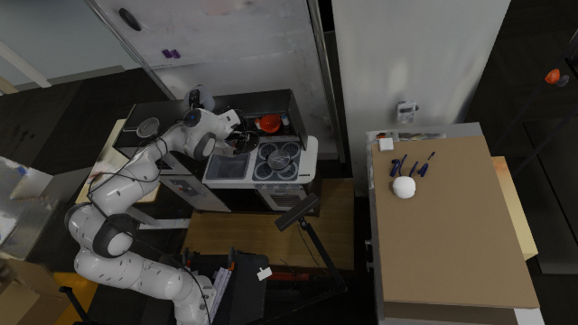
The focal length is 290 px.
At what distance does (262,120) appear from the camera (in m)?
1.46

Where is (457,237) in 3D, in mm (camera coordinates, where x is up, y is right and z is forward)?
(-195, 435, 751)

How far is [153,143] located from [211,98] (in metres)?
0.47

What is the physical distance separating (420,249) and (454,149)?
0.33 meters

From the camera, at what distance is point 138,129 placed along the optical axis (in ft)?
4.74

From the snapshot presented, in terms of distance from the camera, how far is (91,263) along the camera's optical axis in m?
0.80

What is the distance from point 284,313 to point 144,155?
691 mm

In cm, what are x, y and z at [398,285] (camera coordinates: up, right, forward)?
(-30.9, 27.5, 72.8)

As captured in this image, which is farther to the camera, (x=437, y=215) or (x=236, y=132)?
(x=236, y=132)

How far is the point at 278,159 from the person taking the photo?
1617 mm

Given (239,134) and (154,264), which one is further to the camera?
(239,134)

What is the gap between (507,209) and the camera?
0.76m

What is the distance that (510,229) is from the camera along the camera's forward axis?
2.395 ft

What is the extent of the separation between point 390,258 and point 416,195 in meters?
0.20

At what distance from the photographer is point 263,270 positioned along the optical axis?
1366mm

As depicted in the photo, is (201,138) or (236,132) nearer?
(201,138)

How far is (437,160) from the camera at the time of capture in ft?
2.86

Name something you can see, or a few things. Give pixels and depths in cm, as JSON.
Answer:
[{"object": "white rounded blob", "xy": [407, 187], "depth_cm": 82.2}, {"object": "flat brown cardboard", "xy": [431, 240], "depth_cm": 76.3}, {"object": "fridge door", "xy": [204, 199], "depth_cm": 191.3}, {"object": "orange-red bowl", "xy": [265, 122], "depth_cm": 147.2}, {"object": "cooking pot", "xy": [281, 166], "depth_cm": 158.6}]
